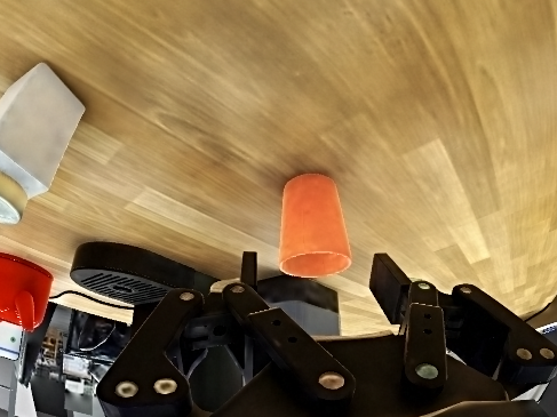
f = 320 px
Query: Is the gap between the fingertips and the red kettle smaller than 200 mm? True or false?
Result: false
Query: Exercise: find the lateral displacement from the fingertips to the orange plastic cup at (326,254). In mm, please.
Result: 12 mm to the right
Query: L/R offset to the spot at (279,160) from the tips? In mm, please.
Result: 18 mm to the left
Query: Report fingertip-to-spot at (54,208) range. In mm, please.
Result: around 211 mm
